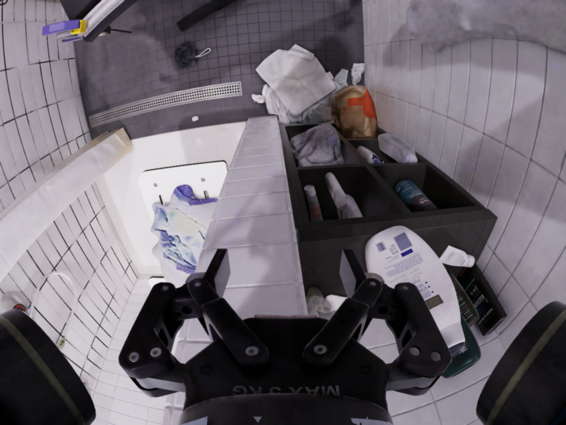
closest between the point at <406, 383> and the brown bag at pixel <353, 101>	point at <406, 383>
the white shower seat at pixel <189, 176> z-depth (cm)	78.3
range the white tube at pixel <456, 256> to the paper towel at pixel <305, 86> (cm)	93.7
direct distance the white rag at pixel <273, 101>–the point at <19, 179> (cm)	121.8
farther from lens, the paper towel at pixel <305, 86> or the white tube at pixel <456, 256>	paper towel
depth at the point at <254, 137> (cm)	81.6
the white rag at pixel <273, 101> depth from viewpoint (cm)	107.1
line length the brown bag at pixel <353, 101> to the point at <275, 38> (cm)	48.6
